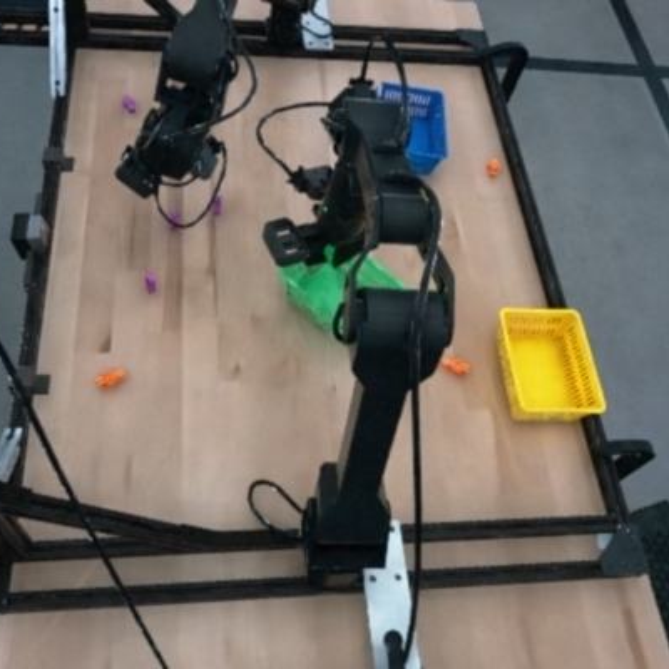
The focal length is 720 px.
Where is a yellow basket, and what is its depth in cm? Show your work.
Pixel: (536, 380)
Edge pixels: (537, 309), (560, 419)
Apparent size = √((560 − 537)² + (419 − 309)²) = 112 px
Actual size ≈ 15.4 cm
Distance from the camera = focal length × actual size ÷ apparent size = 720 × 15.4 ÷ 112 = 99.0 cm
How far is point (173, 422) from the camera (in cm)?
91.9
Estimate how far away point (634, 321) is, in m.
2.121
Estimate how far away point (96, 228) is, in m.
1.057
